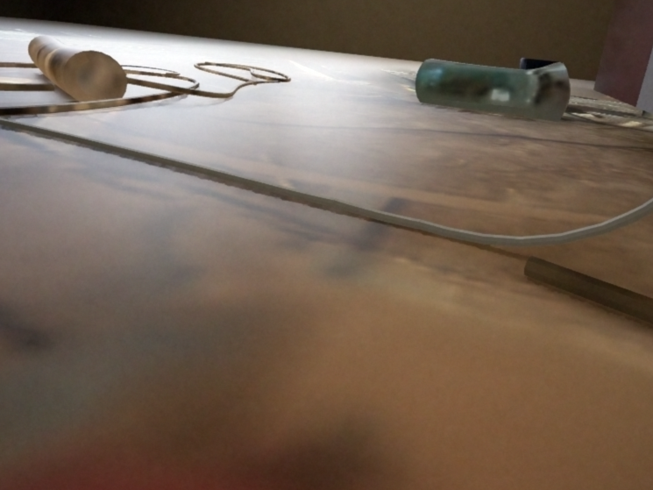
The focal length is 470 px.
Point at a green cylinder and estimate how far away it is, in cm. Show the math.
Position in the image: (443, 81)
Edge pixels: (415, 88), (570, 92)
Size in the image = sqrt((570 - 415)**2 + (92 - 88)**2) = 155 px
Real size ~ 23.2 cm
Depth = focal length * real size / size in the image = 470 * 23.2 / 155 = 70.3 cm
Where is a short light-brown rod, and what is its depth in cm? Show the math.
Position in the image: (101, 81)
Edge pixels: (69, 94), (83, 49)
Size in the image = sqrt((83 - 69)**2 + (94 - 49)**2) = 47 px
Real size ~ 4.5 cm
Depth = focal length * real size / size in the image = 470 * 4.5 / 47 = 45.0 cm
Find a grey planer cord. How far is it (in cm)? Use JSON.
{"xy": [639, 212], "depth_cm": 18.1}
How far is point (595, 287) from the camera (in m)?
0.170
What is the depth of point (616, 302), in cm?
16.6
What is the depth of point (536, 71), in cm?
69.1
